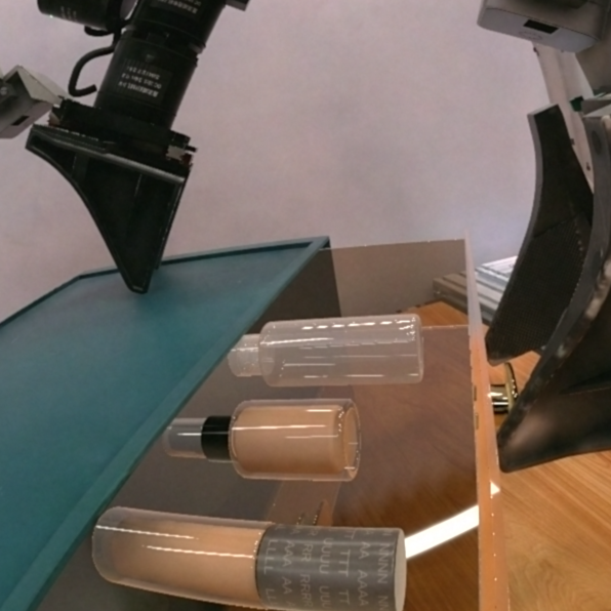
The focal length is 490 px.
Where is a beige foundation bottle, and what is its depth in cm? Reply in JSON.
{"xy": [304, 443], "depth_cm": 20.1}
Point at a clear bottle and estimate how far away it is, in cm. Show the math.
Location: (358, 356)
Edge pixels: (258, 353), (423, 348)
Span in pixels = √((423 − 258)² + (353 − 348)²) = 165 px
True span ≈ 9.7 cm
Depth = focal length × true span / span in pixels = 490 × 9.7 / 165 = 28.8 cm
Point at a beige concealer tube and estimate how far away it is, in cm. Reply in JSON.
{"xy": [215, 568], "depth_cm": 14.6}
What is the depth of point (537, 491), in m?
0.319
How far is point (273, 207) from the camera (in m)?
0.592
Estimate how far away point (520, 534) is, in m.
0.287
